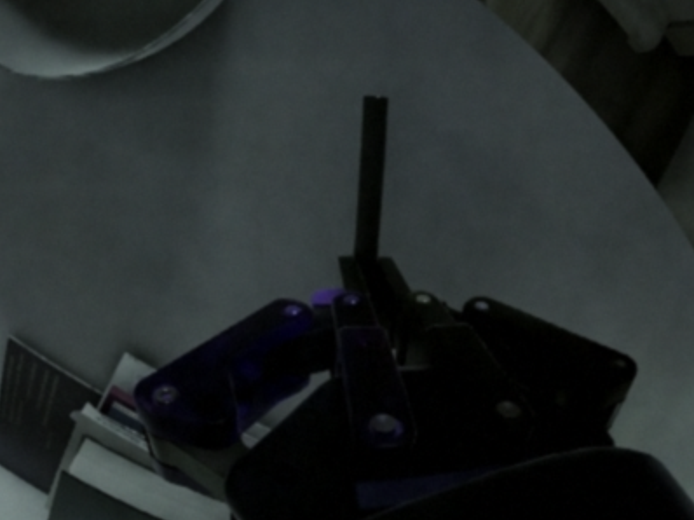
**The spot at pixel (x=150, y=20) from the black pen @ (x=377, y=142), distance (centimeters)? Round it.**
15 cm

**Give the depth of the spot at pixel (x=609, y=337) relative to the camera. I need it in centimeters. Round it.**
30 cm

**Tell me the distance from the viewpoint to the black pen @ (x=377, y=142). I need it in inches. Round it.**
6 in

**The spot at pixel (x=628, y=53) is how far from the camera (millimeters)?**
1024 mm

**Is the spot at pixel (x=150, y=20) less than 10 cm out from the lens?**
no

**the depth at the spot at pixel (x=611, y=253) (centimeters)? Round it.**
27 cm

